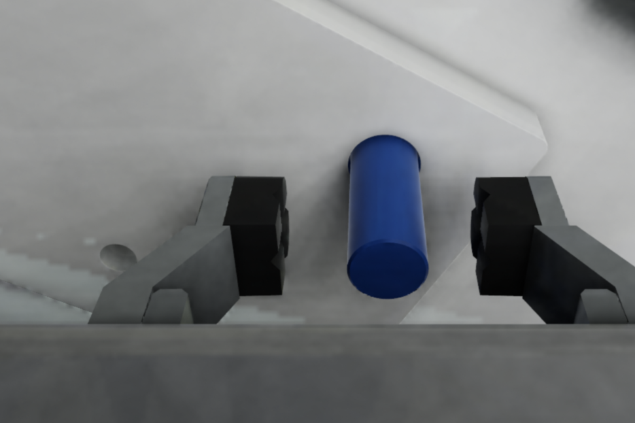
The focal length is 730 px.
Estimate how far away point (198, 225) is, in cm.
12.9
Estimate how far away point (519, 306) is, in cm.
21.5
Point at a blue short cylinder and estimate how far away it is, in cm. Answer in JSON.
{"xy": [395, 189], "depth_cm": 15.0}
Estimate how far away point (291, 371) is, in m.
0.091
